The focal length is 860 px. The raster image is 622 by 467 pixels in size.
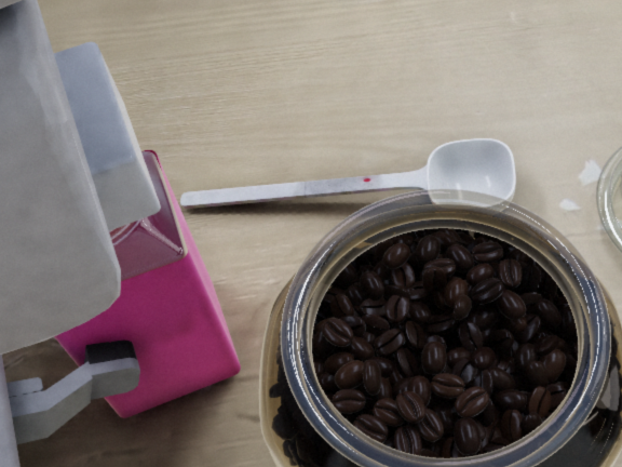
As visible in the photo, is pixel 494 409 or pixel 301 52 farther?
pixel 301 52

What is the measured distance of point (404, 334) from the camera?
259 mm

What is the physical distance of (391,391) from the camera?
0.253m

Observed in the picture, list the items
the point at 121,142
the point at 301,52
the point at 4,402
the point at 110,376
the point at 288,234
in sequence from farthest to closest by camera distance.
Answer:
the point at 301,52 → the point at 288,234 → the point at 110,376 → the point at 4,402 → the point at 121,142

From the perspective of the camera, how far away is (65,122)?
16.0 centimetres

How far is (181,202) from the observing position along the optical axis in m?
0.449

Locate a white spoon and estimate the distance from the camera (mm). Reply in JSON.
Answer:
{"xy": [492, 156], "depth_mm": 431}

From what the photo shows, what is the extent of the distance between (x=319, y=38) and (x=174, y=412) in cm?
23.9

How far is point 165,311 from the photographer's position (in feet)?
1.098

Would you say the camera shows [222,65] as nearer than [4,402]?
No

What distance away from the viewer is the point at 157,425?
38.8 cm

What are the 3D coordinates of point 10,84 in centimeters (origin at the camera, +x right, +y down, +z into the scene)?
(-5.0, -2.5, 14.9)

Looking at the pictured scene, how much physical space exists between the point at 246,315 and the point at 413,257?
15.5 centimetres

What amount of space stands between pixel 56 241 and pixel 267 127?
0.314m

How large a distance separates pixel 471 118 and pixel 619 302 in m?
0.133

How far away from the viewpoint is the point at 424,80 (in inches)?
19.00

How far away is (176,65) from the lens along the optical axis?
20.13 inches

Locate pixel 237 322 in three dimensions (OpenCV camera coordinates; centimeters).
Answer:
(-3.4, 4.2, 41.1)
